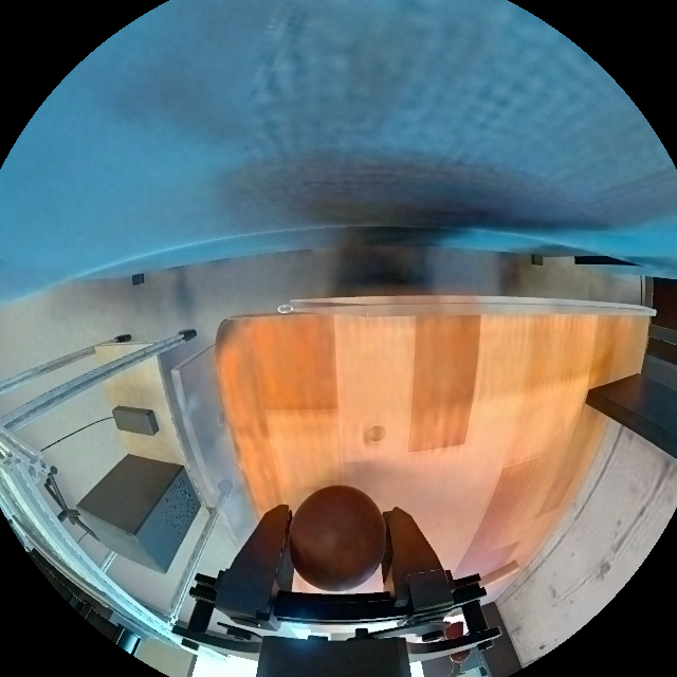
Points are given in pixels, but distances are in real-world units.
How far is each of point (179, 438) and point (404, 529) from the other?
0.64m

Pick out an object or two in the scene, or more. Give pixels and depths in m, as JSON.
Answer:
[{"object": "dark brown egg", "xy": [343, 530], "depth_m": 0.067}]

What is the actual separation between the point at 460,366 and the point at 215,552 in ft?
4.74

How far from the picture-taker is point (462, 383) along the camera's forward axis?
10.1 cm

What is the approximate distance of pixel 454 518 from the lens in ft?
0.40

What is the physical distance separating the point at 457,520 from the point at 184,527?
2.223 feet

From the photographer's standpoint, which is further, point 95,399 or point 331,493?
point 95,399

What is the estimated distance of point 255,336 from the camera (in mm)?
96

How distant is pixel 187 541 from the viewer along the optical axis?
0.85 metres

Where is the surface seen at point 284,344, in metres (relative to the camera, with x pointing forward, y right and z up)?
(0.096, -0.020, -0.002)

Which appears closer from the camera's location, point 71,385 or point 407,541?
point 407,541

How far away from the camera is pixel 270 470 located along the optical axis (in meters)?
0.11

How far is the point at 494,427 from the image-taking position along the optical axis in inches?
4.19

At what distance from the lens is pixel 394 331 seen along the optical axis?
0.314ft

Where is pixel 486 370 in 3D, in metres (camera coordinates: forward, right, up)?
(0.100, 0.064, -0.014)

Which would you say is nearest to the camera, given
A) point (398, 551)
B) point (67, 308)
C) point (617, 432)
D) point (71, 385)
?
point (398, 551)

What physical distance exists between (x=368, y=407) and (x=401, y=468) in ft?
0.12

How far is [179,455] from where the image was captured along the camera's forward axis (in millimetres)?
531
